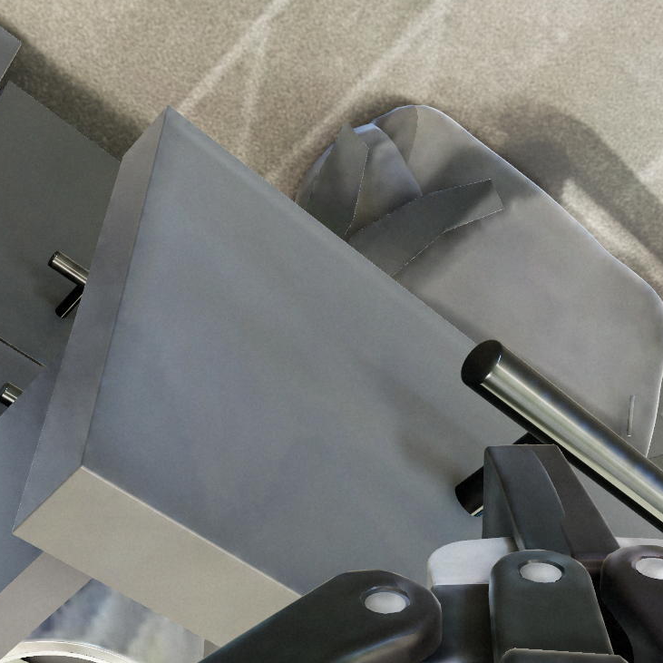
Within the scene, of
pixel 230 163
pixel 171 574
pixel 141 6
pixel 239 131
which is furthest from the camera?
pixel 239 131

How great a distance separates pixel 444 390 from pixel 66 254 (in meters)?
0.54

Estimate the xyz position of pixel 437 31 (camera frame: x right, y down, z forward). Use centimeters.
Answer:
(9.5, -27.0, 96.8)

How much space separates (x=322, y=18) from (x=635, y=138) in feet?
1.06

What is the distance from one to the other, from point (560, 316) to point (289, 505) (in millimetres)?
828

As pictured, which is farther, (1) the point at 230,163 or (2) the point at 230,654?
(1) the point at 230,163

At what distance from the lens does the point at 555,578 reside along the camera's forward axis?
121 mm

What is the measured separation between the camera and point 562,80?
39.31 inches

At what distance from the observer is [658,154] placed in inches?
41.17

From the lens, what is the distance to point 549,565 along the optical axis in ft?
0.41

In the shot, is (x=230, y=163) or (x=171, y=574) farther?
(x=230, y=163)

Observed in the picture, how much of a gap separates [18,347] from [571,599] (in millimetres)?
604

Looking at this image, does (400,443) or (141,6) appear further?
(141,6)

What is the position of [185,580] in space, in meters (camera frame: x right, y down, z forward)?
(-0.025, 0.043, 0.187)

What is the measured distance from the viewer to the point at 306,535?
20.3 cm

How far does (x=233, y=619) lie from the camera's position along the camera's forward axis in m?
0.19

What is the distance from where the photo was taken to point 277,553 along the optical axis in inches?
7.59

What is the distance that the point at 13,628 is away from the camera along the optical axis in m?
0.23

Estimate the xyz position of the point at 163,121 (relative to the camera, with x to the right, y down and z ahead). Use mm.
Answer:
(-43, -54, 276)

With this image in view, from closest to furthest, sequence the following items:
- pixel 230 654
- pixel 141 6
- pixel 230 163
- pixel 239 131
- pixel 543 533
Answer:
pixel 230 654 → pixel 543 533 → pixel 230 163 → pixel 141 6 → pixel 239 131

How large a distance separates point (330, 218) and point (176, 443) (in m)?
0.66

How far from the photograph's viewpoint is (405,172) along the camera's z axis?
934 mm
